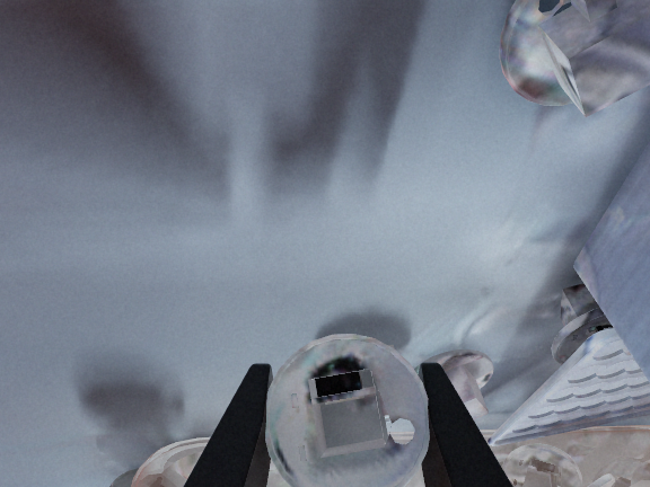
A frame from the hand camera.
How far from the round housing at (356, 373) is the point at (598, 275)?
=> roughly 3.3 in
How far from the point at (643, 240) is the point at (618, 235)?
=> roughly 0.3 in
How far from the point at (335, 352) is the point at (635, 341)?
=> roughly 3.2 in
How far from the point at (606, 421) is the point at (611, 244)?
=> roughly 4.6 in
